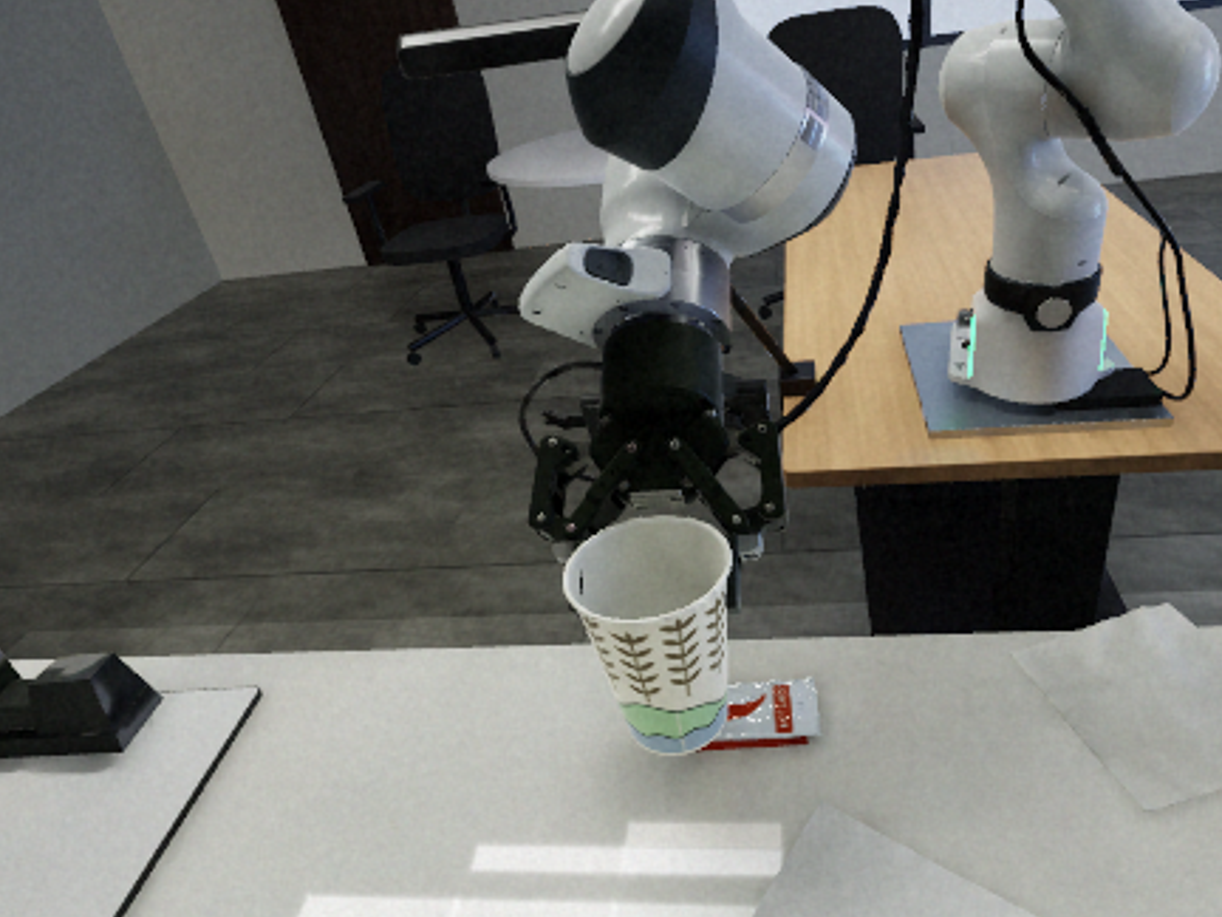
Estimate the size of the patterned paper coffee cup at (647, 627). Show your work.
Physical size ≈ 13.0 cm
Endpoints: (647, 515), (647, 749)
Size in pixels = 749 − 515 = 234 px
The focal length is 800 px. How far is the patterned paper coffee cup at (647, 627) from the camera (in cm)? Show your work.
Distance from the camera = focal length × physical size / size in pixels = 800 × 13.0 / 234 = 44.4 cm
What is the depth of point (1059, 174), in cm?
83.0
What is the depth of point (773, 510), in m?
0.434
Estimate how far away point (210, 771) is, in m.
0.529
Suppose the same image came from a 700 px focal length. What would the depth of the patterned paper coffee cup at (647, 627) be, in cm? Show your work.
Distance from the camera = focal length × physical size / size in pixels = 700 × 13.0 / 234 = 38.9 cm
